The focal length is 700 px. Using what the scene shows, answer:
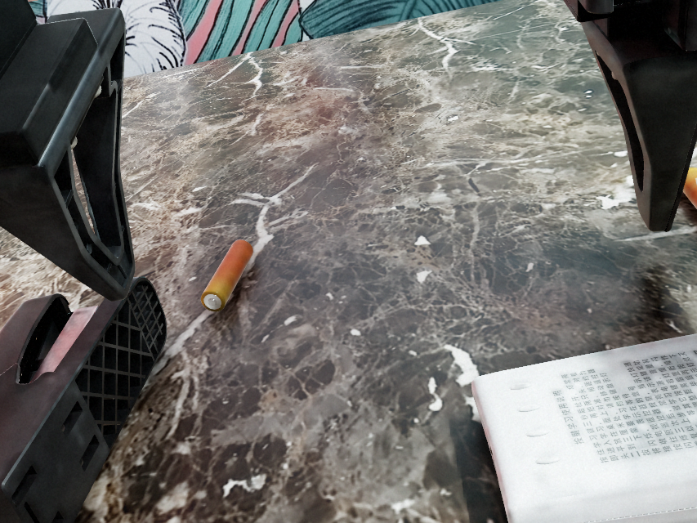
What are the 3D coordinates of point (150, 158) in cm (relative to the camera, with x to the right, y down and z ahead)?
(-13.5, -7.0, 47.2)

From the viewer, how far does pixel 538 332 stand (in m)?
0.230

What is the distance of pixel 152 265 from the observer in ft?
1.077

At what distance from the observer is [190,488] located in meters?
0.198

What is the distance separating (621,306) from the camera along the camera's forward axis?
23.3 centimetres

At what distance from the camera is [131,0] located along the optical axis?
770mm

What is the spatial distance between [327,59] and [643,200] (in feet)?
1.391

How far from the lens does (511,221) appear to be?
0.975ft

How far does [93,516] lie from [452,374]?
0.372ft

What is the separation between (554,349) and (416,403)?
0.155 ft

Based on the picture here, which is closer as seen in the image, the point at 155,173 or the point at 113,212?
the point at 113,212

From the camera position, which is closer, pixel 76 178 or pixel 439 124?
pixel 439 124

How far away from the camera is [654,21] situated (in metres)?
0.203

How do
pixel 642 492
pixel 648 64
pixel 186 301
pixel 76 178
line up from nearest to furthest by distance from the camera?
pixel 642 492 < pixel 648 64 < pixel 186 301 < pixel 76 178

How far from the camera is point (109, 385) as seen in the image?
0.738 feet

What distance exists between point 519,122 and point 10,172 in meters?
0.309

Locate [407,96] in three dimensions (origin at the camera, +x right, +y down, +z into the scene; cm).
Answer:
(4.0, -11.3, 47.9)
